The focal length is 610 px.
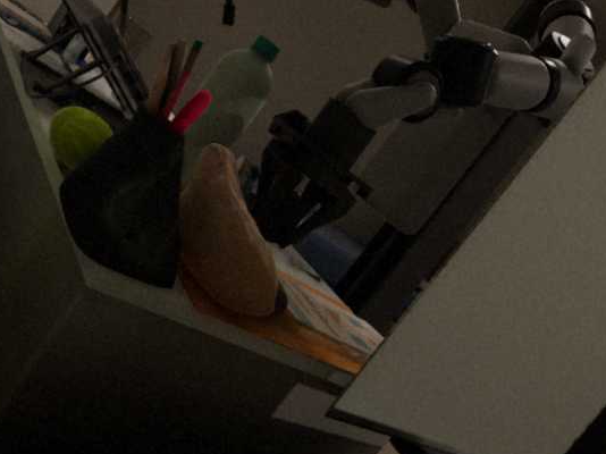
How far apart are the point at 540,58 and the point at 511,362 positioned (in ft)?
1.163

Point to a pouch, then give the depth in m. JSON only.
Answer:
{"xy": [246, 267], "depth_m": 0.465}

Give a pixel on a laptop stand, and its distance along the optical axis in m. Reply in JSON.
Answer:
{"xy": [49, 87], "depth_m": 0.766}

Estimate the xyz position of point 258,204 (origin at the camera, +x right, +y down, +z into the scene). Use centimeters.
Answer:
(-4.3, -2.1, 59.5)

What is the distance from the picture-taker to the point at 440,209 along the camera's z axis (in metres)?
1.246

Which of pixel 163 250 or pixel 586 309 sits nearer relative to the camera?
pixel 163 250

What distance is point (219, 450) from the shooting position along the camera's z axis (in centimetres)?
57.2

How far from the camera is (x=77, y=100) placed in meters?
0.850

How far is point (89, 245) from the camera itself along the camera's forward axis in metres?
0.429

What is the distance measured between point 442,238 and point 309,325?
2.526 ft

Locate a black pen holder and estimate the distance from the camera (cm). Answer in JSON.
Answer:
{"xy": [136, 216], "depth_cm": 45.9}

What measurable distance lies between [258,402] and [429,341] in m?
0.177

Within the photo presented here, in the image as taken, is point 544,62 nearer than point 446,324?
No

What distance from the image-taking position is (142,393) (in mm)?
501

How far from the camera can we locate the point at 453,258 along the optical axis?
555 millimetres

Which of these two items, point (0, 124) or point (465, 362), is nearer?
point (465, 362)

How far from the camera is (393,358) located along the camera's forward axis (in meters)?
0.582

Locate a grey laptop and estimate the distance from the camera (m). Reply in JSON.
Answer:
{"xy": [91, 15], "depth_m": 0.694}

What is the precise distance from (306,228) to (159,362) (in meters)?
0.188

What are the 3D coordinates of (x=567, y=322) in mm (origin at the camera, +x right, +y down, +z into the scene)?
(317, 114, 706)

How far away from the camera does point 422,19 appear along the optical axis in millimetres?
1263
